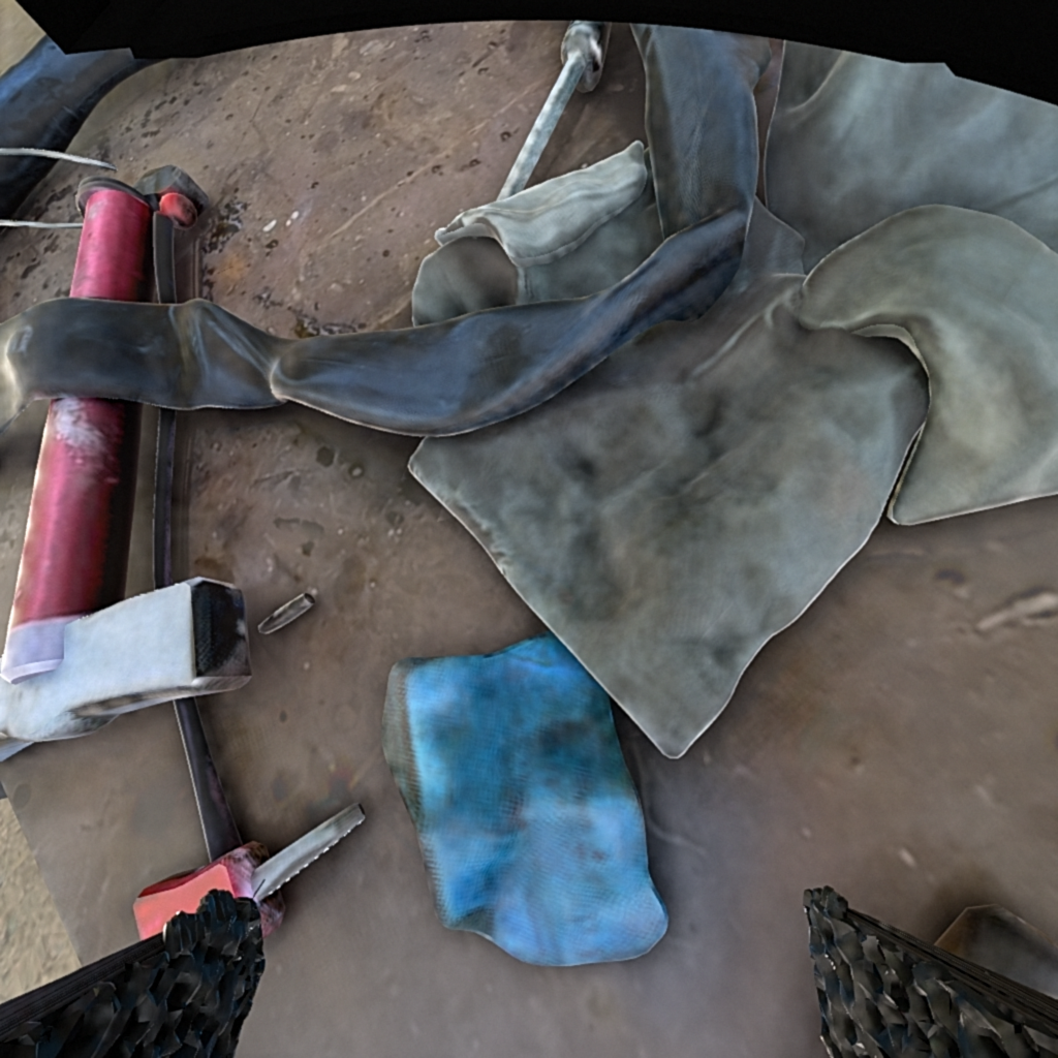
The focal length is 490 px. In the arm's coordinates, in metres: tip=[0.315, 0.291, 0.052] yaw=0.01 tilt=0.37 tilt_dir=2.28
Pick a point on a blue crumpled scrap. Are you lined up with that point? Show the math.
Blue crumpled scrap: at (534, 785)
Where the gripper would land: (577, 836)
Offset right in the picture ≈ -0.012 m
Offset up in the picture ≈ 0.011 m
Picture right, in the arm's axes = (cos(yaw), sin(yaw)) = (cos(0.01), sin(0.01)) = (1.000, 0.010)
Picture up, in the arm's axes = (-sin(yaw), cos(yaw)) = (-0.010, 1.000)
Move = offset right × picture right + offset up × picture up = -0.012 × (1.000, 0.010) + 0.011 × (-0.010, 1.000) = (-0.012, 0.011) m
Target = tip + move = (0.315, 0.291) + (-0.012, 0.011) = (0.303, 0.302) m
Distance to move = √((-0.012)² + 0.011²) = 0.016 m
Lined up (within 0.02 m)? 0.016 < 0.02, so yes
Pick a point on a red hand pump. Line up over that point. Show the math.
Red hand pump: at (81, 539)
Where the gripper would land: (577, 836)
Offset right in the picture ≈ -0.181 m
Offset up in the picture ≈ 0.088 m
Picture right, in the arm's axes = (cos(yaw), sin(yaw)) = (cos(0.01), sin(0.01)) = (1.000, 0.010)
Picture up, in the arm's axes = (-sin(yaw), cos(yaw)) = (-0.010, 1.000)
Move = offset right × picture right + offset up × picture up = -0.181 × (1.000, 0.010) + 0.088 × (-0.010, 1.000) = (-0.182, 0.086) m
Target = tip + move = (0.315, 0.291) + (-0.182, 0.086) = (0.133, 0.377) m
Distance to move = √((-0.182)² + 0.086²) = 0.201 m
Already lined up (within 0.02 m)? 0.201 ≥ 0.02, so no
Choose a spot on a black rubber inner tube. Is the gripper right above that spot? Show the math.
Black rubber inner tube: at (714, 114)
Where the gripper would land: (577, 836)
Offset right in the picture ≈ 0.048 m
Offset up in the picture ≈ 0.183 m
Picture right, in the arm's axes = (cos(yaw), sin(yaw)) = (cos(0.01), sin(0.01)) = (1.000, 0.010)
Picture up, in the arm's axes = (-sin(yaw), cos(yaw)) = (-0.010, 1.000)
Move = offset right × picture right + offset up × picture up = 0.048 × (1.000, 0.010) + 0.183 × (-0.010, 1.000) = (0.046, 0.183) m
Target = tip + move = (0.315, 0.291) + (0.046, 0.183) = (0.361, 0.474) m
Distance to move = √(0.046² + 0.183²) = 0.189 m
Lined up (within 0.02 m)? 0.189 ≥ 0.02, so no
